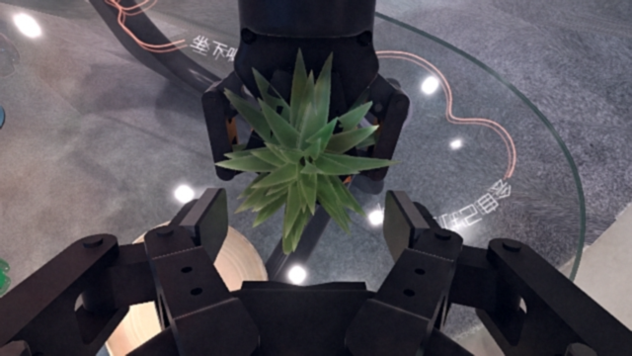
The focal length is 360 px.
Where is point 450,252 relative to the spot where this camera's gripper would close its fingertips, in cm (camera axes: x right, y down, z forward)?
(4.2, 0.7, -5.4)

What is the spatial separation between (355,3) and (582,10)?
3.963ft

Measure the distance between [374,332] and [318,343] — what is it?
14mm

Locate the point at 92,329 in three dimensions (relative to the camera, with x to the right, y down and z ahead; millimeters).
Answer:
(-61, 41, 97)

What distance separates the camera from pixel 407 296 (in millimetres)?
75

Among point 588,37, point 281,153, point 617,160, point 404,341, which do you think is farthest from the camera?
point 588,37

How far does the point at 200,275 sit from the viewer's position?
3.15 inches

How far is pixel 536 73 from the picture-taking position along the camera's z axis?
97.0 cm

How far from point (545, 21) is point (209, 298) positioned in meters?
1.253

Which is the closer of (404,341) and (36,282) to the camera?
(404,341)

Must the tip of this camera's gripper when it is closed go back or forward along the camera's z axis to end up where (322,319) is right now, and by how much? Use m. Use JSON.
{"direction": "back", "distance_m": 0.079}

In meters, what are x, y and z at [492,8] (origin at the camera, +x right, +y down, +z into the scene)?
(0.508, -0.488, 1.025)

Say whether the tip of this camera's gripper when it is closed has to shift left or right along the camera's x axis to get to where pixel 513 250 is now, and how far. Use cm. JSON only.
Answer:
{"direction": "right", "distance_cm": 6.0}

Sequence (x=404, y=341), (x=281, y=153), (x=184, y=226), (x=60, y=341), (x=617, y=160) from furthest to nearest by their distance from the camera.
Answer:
(x=617, y=160) → (x=281, y=153) → (x=184, y=226) → (x=60, y=341) → (x=404, y=341)

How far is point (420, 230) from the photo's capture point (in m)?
0.117

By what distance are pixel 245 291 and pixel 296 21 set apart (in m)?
0.129

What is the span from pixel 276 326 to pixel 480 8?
1185mm

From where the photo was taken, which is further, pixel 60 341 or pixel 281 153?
pixel 281 153

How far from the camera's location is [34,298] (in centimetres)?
7.9

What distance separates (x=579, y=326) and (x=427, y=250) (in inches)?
1.47

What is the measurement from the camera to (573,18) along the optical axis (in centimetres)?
102.0

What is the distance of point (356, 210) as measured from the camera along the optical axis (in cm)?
21.7

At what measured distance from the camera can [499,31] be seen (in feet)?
3.296

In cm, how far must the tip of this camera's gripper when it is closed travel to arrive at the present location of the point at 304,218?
4.5

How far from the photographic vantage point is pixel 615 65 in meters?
0.980

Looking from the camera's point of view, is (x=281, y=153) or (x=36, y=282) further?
(x=281, y=153)

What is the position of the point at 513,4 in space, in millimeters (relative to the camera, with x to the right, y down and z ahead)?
(573, -502, 1030)
